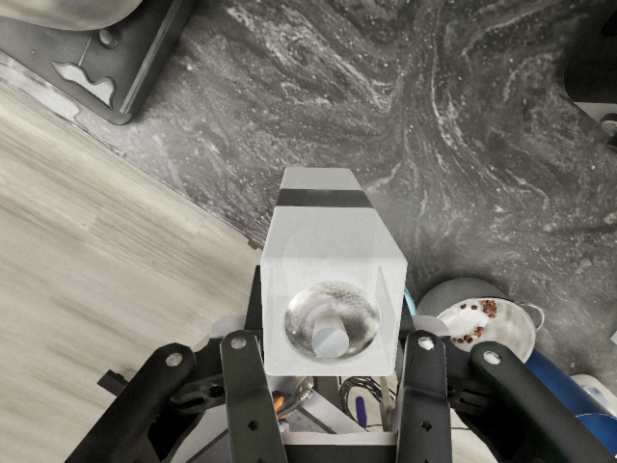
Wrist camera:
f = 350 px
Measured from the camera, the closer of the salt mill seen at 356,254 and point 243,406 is point 243,406.
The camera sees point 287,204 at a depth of 160 mm.
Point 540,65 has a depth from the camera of 330 mm.
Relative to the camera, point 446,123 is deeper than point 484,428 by 239 mm.
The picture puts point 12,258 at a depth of 1355 mm.
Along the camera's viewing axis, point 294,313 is 114 mm out.
